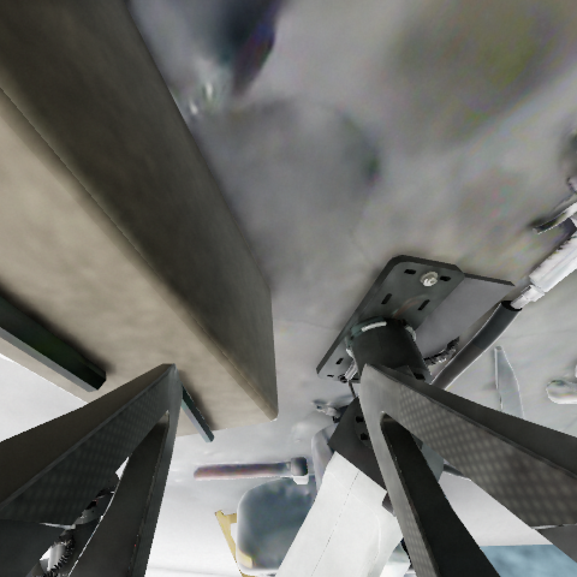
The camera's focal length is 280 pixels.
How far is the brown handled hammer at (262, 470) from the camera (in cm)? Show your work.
Real size ≈ 26.4 cm
Edges: (193, 470), (307, 470)
Size in pixels = 307 - 193 = 114 px
Depth = focal length × real size / size in pixels = 280 × 26.4 / 114 = 64.8 cm
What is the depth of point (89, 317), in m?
0.12
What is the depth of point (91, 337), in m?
0.13
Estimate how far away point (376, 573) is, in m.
0.20
